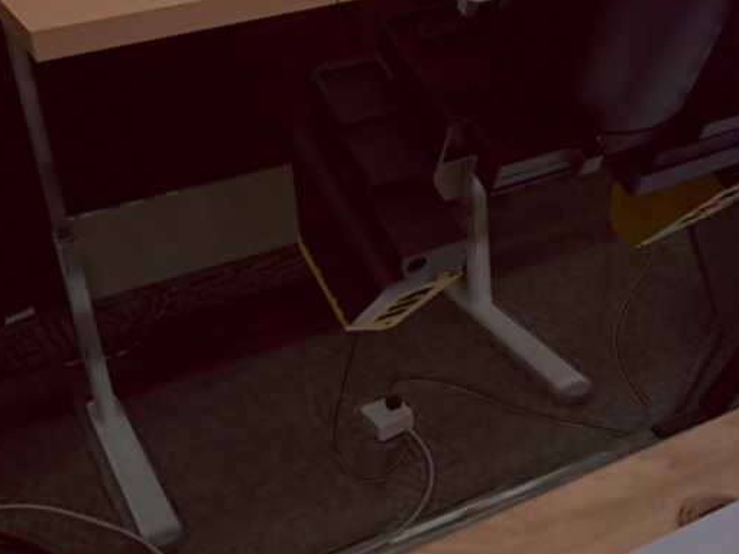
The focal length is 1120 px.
(1) Between the spot at pixel (127, 462) and the spot at pixel (389, 329), which is at greater depth? Reply in plain English.
Solution: The spot at pixel (389, 329) is the more distant one.
(2) Camera distance of the spot at pixel (609, 87)? A rough figure will do. Reply in plain English.
Solution: Close to 0.3 m.
(3) Tell me how far it is between the spot at pixel (366, 385) and the spot at pixel (389, 329). A rough figure will do. Reply in plain English.
Solution: Best guess: 0.2 m.
(4) Which lies at the greater depth: the spot at pixel (127, 456) or the spot at pixel (0, 126)? Reply in plain English.
Solution: The spot at pixel (0, 126), by depth.
(5) distance from the spot at pixel (609, 87) to the spot at pixel (127, 456)? A rough figure will do. Reply in plain English.
Solution: I'd say 1.6 m.
(6) Where along the depth axis is the spot at pixel (460, 410), counting from the camera? A rough figure will do. Reply in plain English.
Solution: It's about 1.9 m away.
(7) How far is the spot at pixel (366, 385) from where the picture was taken? A rough figure will do. Reply in plain English.
Solution: The camera is 2.0 m from the spot at pixel (366, 385).
